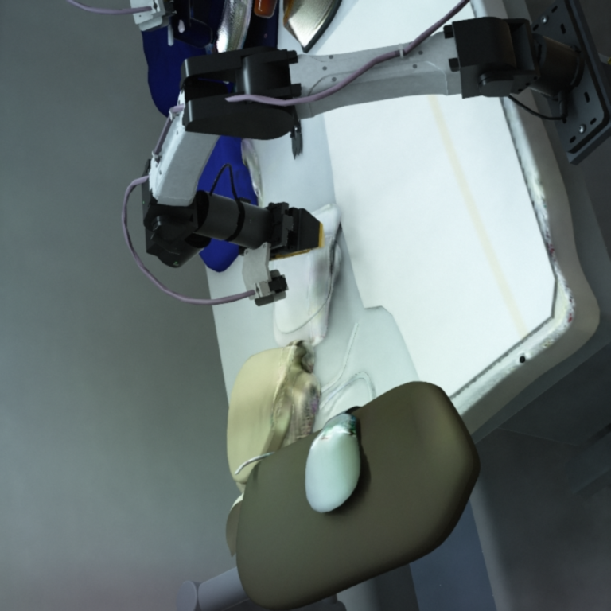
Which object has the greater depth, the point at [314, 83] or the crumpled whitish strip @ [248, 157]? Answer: The crumpled whitish strip @ [248, 157]
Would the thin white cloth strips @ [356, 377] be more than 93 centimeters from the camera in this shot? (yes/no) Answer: Yes
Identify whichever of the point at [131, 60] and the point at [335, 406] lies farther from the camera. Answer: The point at [131, 60]
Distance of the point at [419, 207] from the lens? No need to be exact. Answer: 210 centimeters
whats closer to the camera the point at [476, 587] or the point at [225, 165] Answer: The point at [225, 165]
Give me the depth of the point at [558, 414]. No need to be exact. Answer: 264 centimeters
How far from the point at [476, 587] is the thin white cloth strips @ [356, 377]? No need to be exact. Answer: 95 centimeters
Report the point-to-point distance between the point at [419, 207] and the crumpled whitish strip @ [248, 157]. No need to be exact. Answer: 46 centimeters
